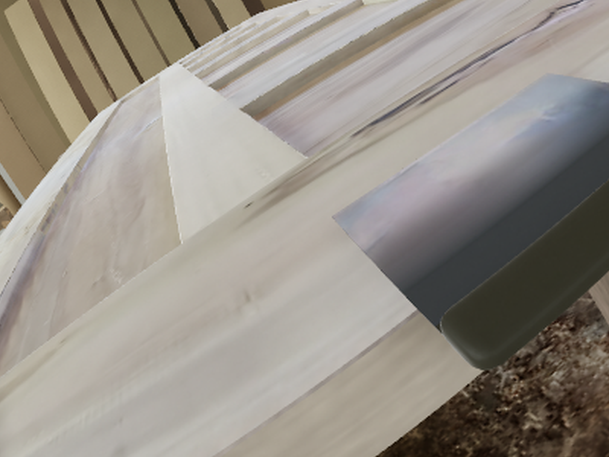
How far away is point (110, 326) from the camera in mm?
211

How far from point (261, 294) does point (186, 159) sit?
0.793ft

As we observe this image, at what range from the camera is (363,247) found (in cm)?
15.4

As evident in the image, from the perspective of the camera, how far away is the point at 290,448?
124mm

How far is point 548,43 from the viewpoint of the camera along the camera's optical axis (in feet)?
0.693

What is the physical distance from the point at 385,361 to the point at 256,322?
0.048 m

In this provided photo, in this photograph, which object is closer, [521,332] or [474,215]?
[521,332]

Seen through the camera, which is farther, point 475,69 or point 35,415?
point 475,69

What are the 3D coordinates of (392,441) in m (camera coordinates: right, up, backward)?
(0.023, -0.062, -0.135)

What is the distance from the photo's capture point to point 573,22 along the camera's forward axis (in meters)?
0.218

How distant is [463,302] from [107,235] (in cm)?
34.2

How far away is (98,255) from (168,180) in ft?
0.314

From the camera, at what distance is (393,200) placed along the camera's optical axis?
0.167 m

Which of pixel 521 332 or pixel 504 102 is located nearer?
pixel 521 332

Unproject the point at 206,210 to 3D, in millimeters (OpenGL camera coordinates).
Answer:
(-52, 8, -262)

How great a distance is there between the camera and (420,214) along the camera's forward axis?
151 mm

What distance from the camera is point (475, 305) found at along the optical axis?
0.103 metres
